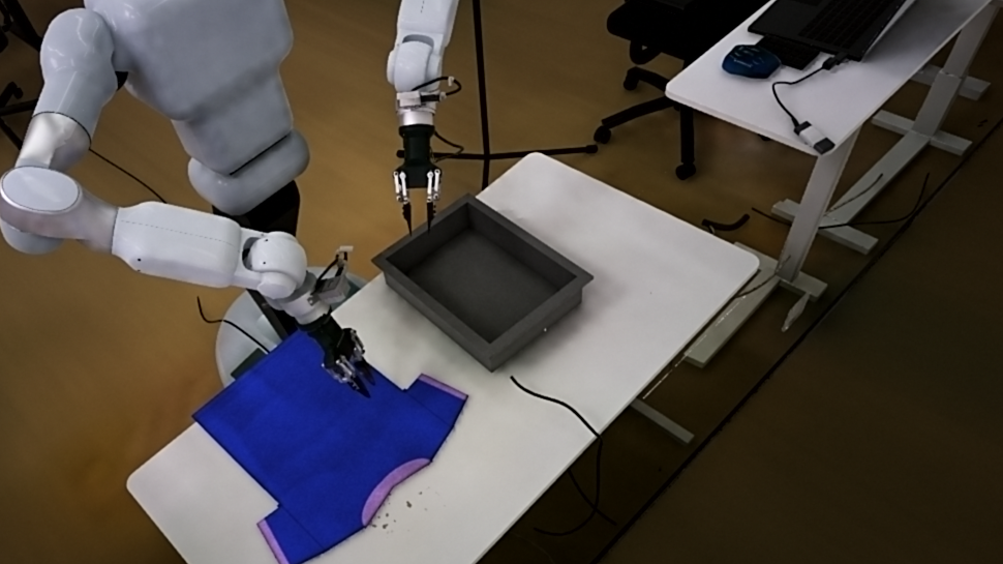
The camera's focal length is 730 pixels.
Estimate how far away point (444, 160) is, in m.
2.939
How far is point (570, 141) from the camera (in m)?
2.889
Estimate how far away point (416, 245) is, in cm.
155.9
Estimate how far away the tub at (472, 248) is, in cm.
153.2
